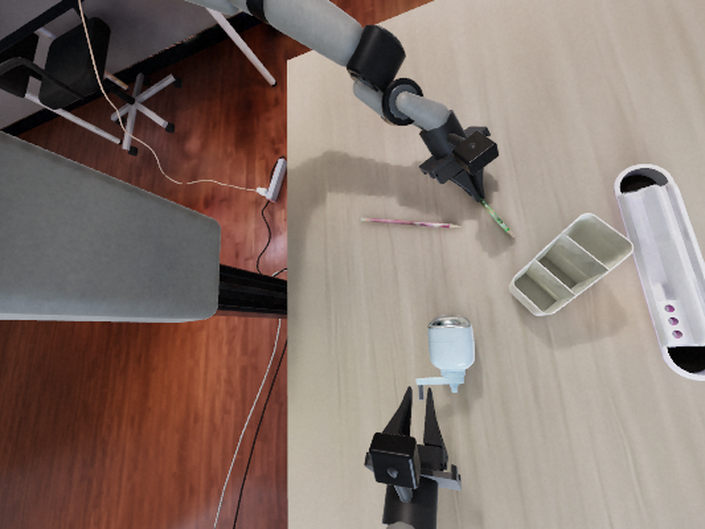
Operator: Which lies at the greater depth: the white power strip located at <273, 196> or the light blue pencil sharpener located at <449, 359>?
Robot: The white power strip
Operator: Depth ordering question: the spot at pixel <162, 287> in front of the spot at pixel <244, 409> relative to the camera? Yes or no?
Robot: Yes
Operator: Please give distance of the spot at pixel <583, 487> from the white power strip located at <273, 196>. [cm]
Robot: Roughly 158.1 centimeters
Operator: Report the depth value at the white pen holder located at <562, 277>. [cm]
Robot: Roughly 42.2 centimeters
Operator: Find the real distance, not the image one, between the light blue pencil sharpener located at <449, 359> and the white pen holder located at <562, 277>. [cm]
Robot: Roughly 21.6 centimeters
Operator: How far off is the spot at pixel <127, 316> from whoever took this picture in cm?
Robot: Roughly 38.7 centimeters
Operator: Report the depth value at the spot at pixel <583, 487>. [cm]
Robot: Roughly 37.0 centimeters
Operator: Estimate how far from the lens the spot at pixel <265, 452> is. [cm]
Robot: Roughly 139.8 centimeters
